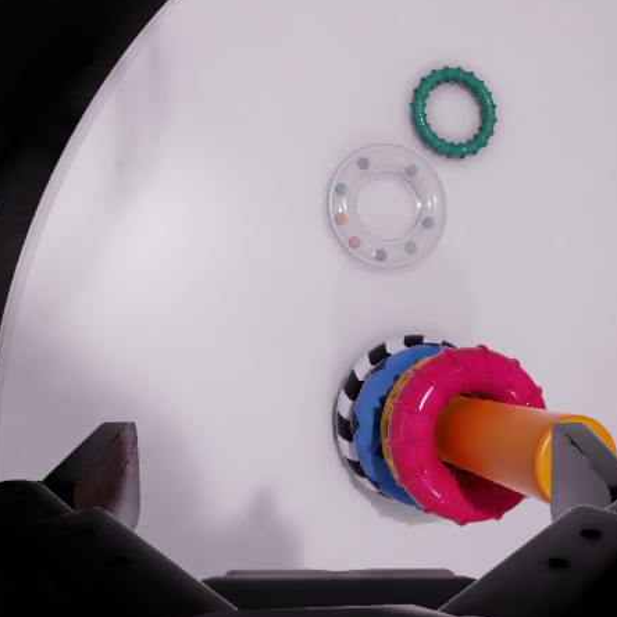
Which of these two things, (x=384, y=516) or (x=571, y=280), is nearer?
(x=384, y=516)

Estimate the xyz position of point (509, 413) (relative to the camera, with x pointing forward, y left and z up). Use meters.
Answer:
(0.364, -0.094, -0.049)

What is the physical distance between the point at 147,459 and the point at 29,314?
0.107m

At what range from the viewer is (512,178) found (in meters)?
0.535

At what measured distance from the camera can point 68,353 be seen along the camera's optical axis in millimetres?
458

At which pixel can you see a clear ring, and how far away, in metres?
(363, 163), 0.482 metres

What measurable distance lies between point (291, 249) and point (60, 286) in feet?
0.455

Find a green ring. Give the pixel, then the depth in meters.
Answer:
(478, 89), 0.519 meters

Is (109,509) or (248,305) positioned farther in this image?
(248,305)

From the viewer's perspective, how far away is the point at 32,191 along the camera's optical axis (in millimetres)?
1476

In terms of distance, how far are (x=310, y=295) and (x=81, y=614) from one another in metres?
0.416

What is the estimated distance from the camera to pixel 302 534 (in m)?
0.492

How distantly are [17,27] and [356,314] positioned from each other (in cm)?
125.1

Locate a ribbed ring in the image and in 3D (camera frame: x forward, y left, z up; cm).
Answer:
(414, 435), at (40.4, -5.5, -6.5)

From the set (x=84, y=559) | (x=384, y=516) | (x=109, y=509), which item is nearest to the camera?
(x=84, y=559)

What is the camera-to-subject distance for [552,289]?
541 mm

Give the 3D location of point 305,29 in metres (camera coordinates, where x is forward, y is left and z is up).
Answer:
(0.498, 0.002, 0.181)

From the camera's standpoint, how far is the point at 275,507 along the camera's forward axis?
48.8cm

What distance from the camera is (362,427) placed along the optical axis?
45.3 centimetres

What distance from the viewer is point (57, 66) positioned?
1.393 metres
